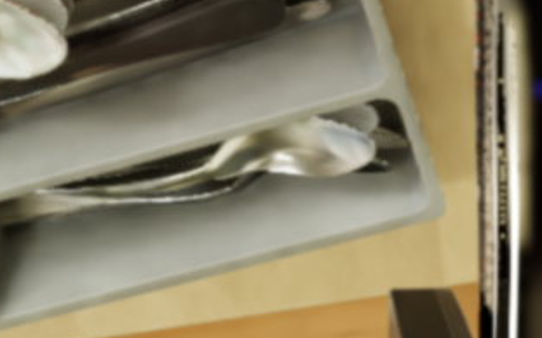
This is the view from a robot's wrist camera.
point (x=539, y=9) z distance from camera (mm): 148
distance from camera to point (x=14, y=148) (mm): 546
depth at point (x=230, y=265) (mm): 568
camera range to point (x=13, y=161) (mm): 541
